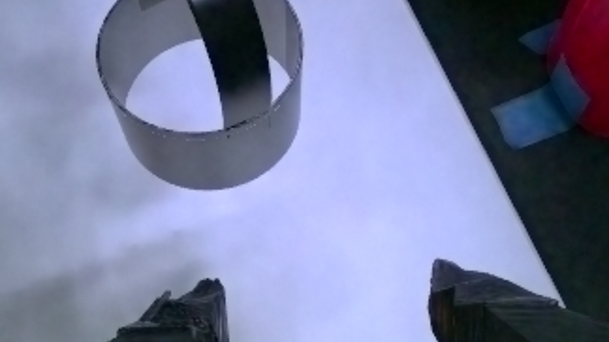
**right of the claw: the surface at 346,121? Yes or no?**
Yes

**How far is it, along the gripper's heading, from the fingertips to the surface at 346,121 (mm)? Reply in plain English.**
The fingertips would come level with the surface at 346,121 after a forward move of 205 mm.

